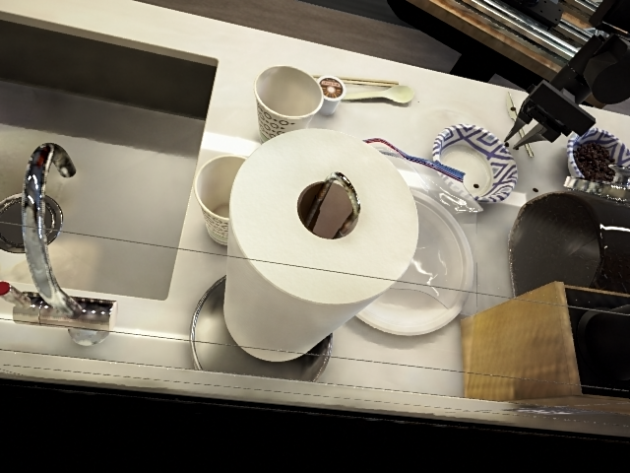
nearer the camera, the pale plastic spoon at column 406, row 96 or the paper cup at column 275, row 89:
paper cup
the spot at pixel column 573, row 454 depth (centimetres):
153
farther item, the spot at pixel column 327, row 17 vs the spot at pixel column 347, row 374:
spot at pixel column 327, row 17
